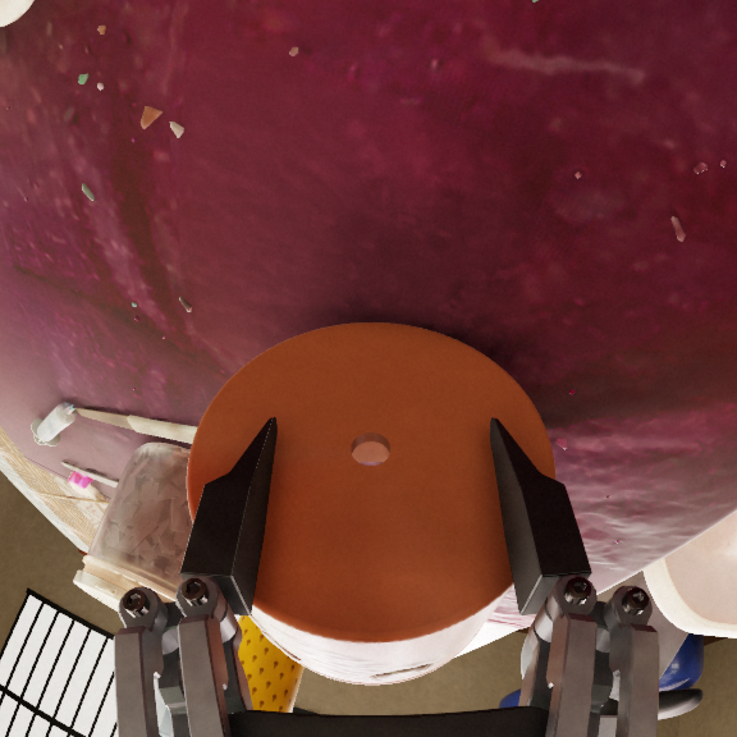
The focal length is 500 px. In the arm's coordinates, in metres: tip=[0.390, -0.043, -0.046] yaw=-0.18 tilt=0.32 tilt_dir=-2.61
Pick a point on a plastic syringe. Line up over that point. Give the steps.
Plastic syringe: pixel (62, 420)
Going straight down, the gripper lands at: (414, 314)
Offset right in the picture ≈ -0.250 m
Offset up in the picture ≈ -0.140 m
Picture right, in the arm's axes = (cos(yaw), sin(yaw)) = (cos(-0.18), sin(-0.18)) = (0.984, -0.179)
Picture up, in the arm's axes = (-sin(yaw), cos(yaw)) = (0.179, 0.984)
Move = offset right * picture right + offset up * picture up = -0.250 * (0.984, -0.179) + (-0.140) * (0.179, 0.984) = (-0.271, -0.093) m
Goal = tip + move = (0.390, -0.043) + (-0.271, -0.093) = (0.119, -0.136) m
Distance to move = sqrt((-0.271)^2 + (-0.093)^2) = 0.287 m
Lined up before the move (within 0.02 m)? 0.287 >= 0.02, so no
